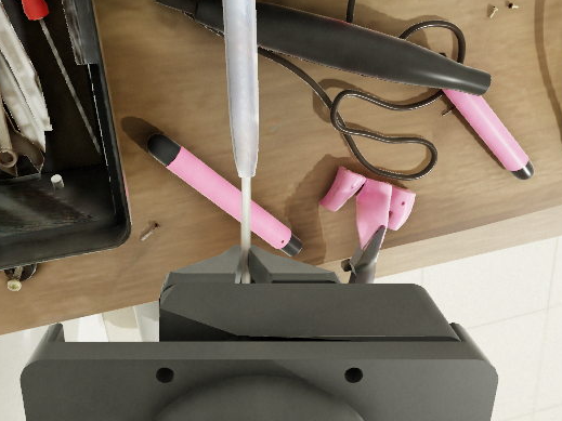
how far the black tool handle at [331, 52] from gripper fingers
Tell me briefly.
From the end effector fingertips to the black tool handle at [331, 52] it is 0.174 meters.
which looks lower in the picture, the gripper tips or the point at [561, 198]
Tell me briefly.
In the picture, the gripper tips appear lower than the point at [561, 198].
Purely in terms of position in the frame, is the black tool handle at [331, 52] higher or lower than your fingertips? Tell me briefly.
In the frame, the black tool handle at [331, 52] appears higher than the fingertips.
